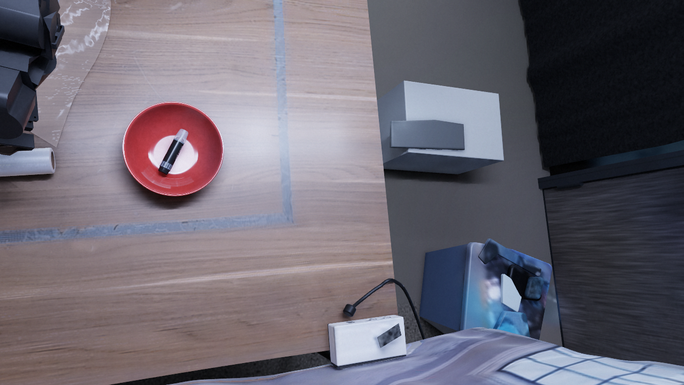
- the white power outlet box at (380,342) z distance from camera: 93.1 cm
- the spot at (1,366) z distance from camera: 76.4 cm
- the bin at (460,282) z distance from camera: 168.3 cm
